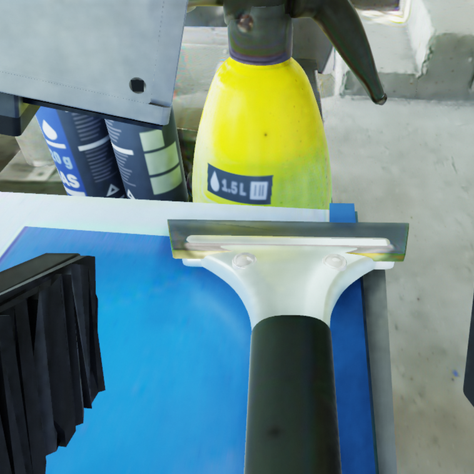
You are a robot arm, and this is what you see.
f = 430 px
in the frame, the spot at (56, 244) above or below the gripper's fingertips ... Above.
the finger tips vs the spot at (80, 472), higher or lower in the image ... Higher.
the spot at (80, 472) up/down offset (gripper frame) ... 66 mm down.
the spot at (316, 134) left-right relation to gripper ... Right.
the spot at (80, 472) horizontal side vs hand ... Left.
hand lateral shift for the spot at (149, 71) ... 38 mm left.
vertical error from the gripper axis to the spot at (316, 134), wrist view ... 48 mm up.
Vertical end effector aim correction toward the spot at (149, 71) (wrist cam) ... Up.
